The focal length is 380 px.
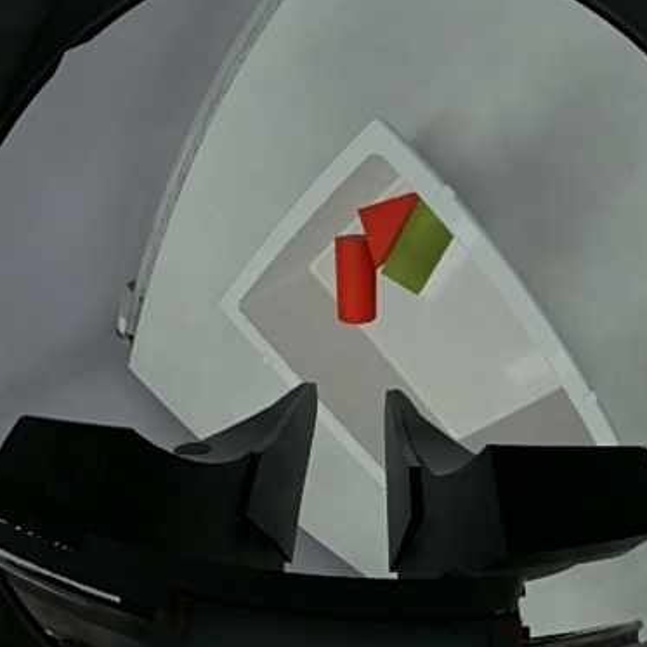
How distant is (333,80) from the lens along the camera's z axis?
0.672ft

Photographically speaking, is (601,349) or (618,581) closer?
(601,349)

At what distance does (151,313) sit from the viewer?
358 mm

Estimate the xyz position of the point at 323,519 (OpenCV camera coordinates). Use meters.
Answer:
(-0.003, 0.202, 0.363)

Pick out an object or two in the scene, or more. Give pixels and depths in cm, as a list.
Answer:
- red block (359, 295): 22.3 cm

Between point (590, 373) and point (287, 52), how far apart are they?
0.916ft

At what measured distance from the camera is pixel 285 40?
0.21m

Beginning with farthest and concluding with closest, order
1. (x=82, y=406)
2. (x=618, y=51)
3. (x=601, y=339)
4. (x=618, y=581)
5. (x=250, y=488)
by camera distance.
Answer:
(x=82, y=406) > (x=618, y=581) > (x=601, y=339) > (x=618, y=51) > (x=250, y=488)

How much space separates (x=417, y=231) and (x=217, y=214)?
154 mm

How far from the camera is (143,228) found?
40.3 cm

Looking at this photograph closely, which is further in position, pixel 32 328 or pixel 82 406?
pixel 82 406

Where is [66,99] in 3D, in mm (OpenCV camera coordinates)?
(-186, -168, 205)

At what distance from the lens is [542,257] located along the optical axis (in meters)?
0.19

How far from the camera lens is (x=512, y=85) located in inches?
6.40

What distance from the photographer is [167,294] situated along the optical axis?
336 millimetres

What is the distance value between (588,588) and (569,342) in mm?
272

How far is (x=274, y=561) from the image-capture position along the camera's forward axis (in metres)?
0.10
